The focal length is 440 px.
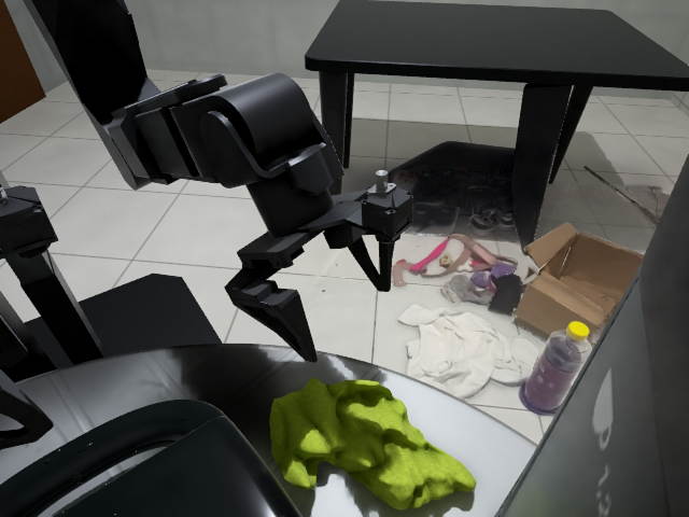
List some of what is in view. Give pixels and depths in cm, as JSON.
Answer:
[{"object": "black table", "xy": [496, 42], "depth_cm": 137.5}, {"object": "grey rag", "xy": [458, 290], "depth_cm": 149.2}, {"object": "white cloth", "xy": [458, 344], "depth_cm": 132.7}, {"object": "lime green cloth", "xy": [312, 420], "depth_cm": 38.2}, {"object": "pink straps", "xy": [463, 238], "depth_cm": 173.4}]

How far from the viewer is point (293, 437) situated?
0.369 m

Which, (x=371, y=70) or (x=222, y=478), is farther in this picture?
(x=371, y=70)

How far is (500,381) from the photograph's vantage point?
124.7 cm

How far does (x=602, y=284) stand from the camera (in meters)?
1.515

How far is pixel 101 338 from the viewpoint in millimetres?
1062

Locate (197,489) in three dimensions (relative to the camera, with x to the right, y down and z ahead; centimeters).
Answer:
(-9.6, 15.1, 28.6)

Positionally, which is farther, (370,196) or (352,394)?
(352,394)

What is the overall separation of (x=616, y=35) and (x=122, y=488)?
181.2 cm

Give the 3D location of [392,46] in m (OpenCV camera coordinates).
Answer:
(0.146, -0.643, 1.328)

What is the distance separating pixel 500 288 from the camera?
1520 mm

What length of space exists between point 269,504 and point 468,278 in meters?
1.384

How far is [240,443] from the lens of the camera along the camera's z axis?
313 millimetres

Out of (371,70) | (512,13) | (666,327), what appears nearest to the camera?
(666,327)

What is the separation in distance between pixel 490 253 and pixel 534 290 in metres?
0.310

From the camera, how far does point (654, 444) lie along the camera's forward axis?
0.393 ft

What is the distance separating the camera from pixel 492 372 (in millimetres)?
1261

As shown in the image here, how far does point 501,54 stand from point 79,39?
1.165 metres
